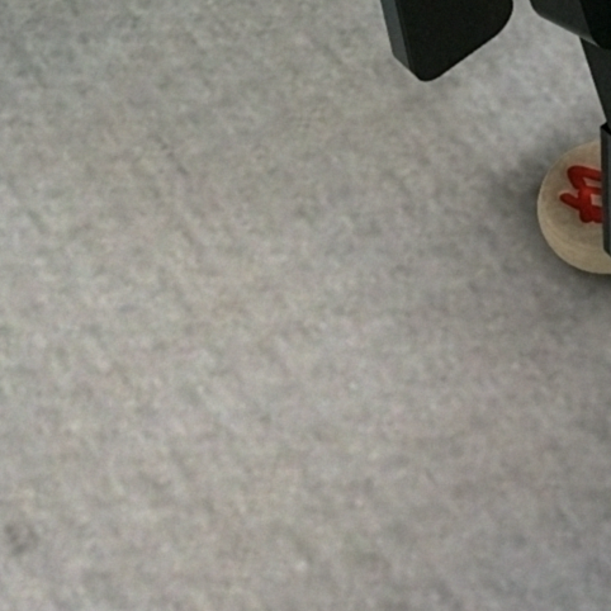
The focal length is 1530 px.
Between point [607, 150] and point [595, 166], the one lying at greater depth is point [595, 166].
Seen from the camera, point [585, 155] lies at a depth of 27.8 cm.
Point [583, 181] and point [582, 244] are 1.3 cm apart.
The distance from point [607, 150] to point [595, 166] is 6.2 cm.
